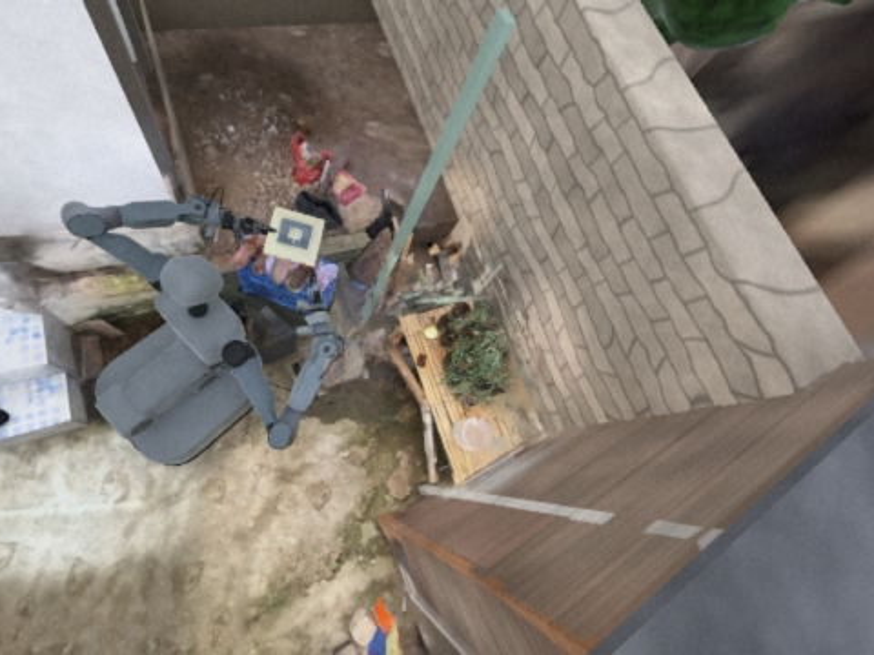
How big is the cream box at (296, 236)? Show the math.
Real span ≈ 16.9 cm
Edges: (277, 232), (320, 242)
Span in pixels = √((320 − 277)² + (242 − 232)²) = 44 px
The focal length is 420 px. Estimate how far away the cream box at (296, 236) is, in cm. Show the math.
Depth = focal length × real span / span in pixels = 420 × 16.9 / 44 = 161.3 cm
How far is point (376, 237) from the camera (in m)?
2.17
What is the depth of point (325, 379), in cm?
221.6
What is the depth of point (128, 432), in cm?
170.2
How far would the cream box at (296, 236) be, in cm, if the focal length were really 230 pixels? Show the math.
Depth = focal length × real span / span in pixels = 230 × 16.9 / 44 = 88.3 cm
